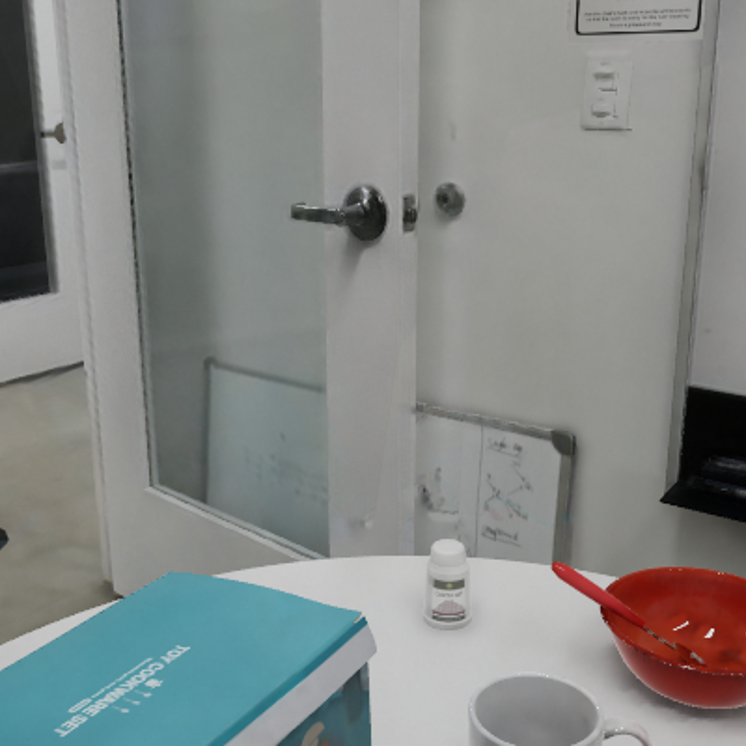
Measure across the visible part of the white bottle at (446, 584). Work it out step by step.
Real size ≈ 7.9 cm
Edges: (446, 539), (446, 629)
Apparent size = 629 - 539 = 90 px
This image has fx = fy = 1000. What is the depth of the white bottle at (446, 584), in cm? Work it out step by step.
Depth = focal length · real size / apparent size = 1000 · 7.9 / 90 = 87.8 cm
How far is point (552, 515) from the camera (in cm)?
176.6
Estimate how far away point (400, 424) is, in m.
1.649
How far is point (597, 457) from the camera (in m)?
1.712
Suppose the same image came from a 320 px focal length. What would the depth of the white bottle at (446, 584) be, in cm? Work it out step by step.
Depth = focal length · real size / apparent size = 320 · 7.9 / 90 = 28.1 cm
